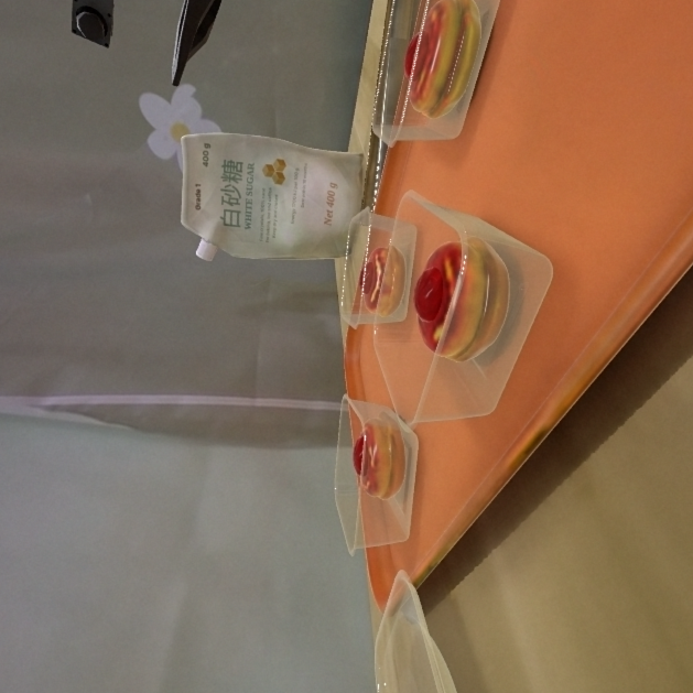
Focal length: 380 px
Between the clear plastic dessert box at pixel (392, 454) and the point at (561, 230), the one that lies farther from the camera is the clear plastic dessert box at pixel (392, 454).
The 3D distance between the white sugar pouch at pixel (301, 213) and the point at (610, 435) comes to three hundred fifty-eight millimetres.
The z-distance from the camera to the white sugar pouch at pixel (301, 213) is three hundred ninety-one millimetres.
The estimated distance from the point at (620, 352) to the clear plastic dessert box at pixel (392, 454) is one hundred sixteen millimetres.
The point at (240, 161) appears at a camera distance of three hundred eighty-two millimetres.
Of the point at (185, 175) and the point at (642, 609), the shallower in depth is the point at (642, 609).
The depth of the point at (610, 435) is ninety millimetres.
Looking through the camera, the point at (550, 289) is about one hundred seven millimetres away.
